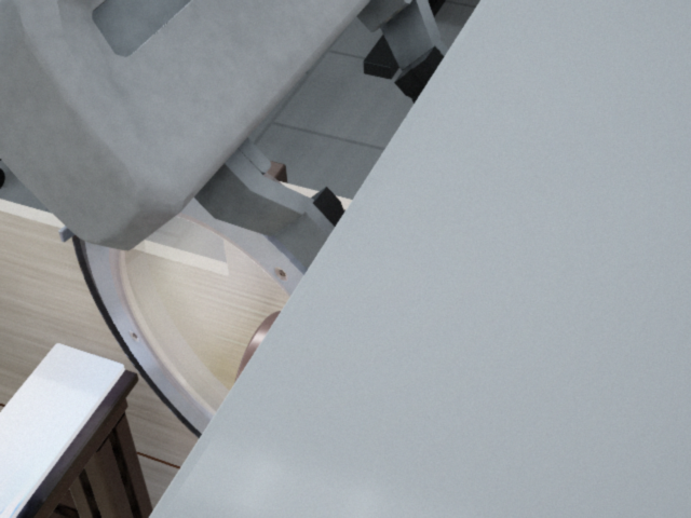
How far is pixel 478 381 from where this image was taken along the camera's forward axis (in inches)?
9.80

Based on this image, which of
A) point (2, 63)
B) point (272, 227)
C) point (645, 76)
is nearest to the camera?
point (2, 63)

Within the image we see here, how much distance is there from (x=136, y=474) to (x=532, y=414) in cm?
64.1

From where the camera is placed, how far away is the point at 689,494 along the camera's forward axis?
226 mm

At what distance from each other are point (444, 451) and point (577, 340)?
0.142ft

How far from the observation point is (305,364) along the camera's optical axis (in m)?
0.255

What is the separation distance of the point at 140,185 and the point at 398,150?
6.9cm

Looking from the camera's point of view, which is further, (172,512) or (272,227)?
(272,227)

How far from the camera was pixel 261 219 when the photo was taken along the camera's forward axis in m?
0.346

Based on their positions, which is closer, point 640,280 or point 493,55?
point 640,280

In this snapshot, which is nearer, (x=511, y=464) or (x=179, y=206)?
(x=511, y=464)

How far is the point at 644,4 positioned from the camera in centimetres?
35.5

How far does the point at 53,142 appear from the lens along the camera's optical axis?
11.94 inches

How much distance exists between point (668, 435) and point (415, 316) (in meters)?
0.062

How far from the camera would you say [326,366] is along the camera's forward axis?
0.254 meters

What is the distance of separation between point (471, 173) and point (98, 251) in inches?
15.42

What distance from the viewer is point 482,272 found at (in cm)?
27.3

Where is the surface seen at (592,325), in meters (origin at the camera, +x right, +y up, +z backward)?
(0.056, -0.015, -0.259)

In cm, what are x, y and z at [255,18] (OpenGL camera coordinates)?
(-2.7, 7.3, -34.7)

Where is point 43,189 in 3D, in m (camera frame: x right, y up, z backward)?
(-0.084, 0.019, -0.317)

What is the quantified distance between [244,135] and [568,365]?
0.126 metres

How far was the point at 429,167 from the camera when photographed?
0.302m

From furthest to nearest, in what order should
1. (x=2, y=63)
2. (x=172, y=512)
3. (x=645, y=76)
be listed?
(x=645, y=76) > (x=2, y=63) > (x=172, y=512)
